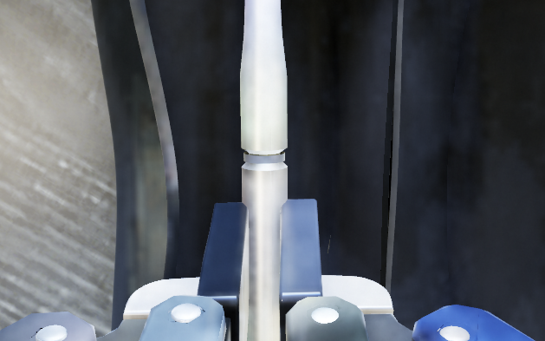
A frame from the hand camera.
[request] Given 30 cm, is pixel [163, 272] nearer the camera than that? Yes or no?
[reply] yes
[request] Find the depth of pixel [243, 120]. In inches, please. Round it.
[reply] About 6 in.
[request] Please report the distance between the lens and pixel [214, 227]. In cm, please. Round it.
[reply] Estimated at 14 cm.
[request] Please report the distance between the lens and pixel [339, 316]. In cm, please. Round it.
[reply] Roughly 11 cm from the viewpoint.
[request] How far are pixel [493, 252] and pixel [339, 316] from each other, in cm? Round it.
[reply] Estimated: 8 cm.
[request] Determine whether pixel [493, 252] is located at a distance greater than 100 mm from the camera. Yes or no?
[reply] yes
